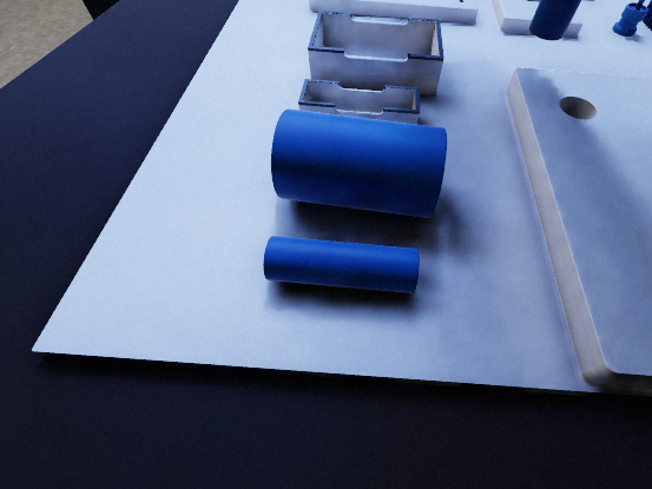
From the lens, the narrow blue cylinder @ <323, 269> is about 11.2 cm away.
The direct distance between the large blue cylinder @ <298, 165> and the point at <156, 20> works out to 19.7 cm.
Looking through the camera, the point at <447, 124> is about 16.4 cm away.
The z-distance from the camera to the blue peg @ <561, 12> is 13.2 cm.
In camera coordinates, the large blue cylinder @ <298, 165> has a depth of 11.9 cm.
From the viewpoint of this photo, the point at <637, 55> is 18.7 cm away.
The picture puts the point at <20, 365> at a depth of 12.5 cm.
